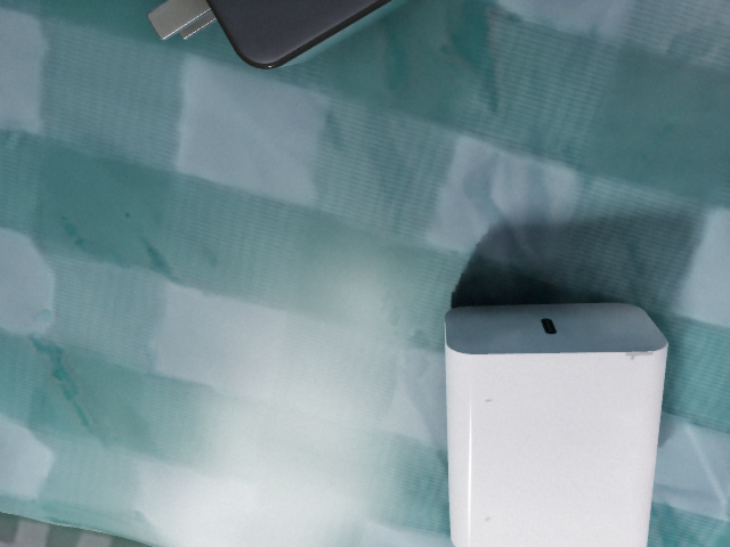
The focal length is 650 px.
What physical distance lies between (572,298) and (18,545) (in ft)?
2.212

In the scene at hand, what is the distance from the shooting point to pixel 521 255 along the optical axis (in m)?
0.171

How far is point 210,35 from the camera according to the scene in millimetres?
159

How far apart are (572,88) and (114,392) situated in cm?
15.5

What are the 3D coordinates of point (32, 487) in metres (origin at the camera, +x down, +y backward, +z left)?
(0.069, -0.211, 0.108)

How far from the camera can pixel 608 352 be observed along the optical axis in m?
0.147

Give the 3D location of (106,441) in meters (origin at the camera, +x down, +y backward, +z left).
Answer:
(0.052, -0.202, 0.081)

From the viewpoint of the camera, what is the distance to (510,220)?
168 mm

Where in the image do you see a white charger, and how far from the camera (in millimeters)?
(552, 443), 157 millimeters

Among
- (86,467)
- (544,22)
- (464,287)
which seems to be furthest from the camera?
(86,467)

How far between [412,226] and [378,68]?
0.040m

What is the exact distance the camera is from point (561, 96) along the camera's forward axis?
0.513 feet

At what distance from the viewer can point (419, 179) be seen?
0.545ft

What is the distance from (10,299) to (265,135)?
91 mm

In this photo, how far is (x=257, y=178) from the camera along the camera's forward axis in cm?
17.0

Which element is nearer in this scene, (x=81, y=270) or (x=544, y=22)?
(x=544, y=22)

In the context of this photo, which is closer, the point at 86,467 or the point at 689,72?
the point at 689,72

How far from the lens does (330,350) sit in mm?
186
